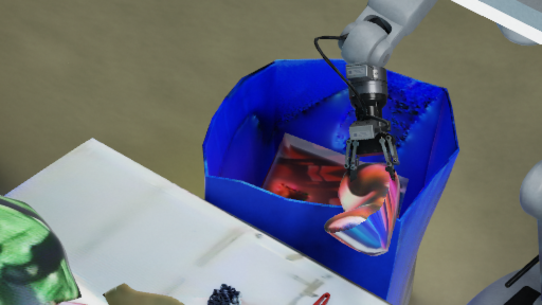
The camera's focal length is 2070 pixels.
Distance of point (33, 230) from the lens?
About 355 centimetres

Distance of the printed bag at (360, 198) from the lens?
About 390 centimetres

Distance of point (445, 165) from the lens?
About 422 centimetres

